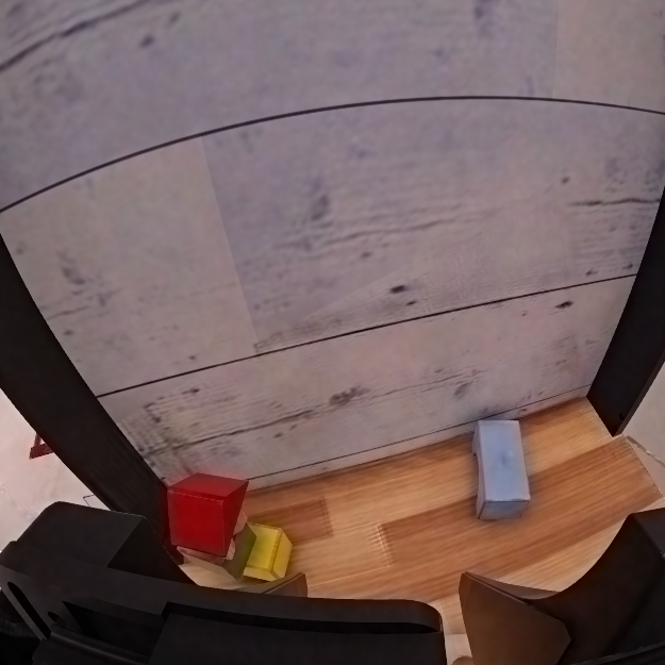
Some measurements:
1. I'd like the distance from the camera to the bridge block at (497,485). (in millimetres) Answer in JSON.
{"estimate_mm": 225}
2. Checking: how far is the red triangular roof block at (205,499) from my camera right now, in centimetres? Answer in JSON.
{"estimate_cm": 16.3}
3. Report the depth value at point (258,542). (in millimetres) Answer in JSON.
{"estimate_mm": 218}
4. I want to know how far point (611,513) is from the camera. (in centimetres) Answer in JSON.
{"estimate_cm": 22.0}
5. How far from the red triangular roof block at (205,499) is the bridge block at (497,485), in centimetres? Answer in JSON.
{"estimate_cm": 16.6}
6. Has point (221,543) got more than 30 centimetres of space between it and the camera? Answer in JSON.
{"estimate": false}
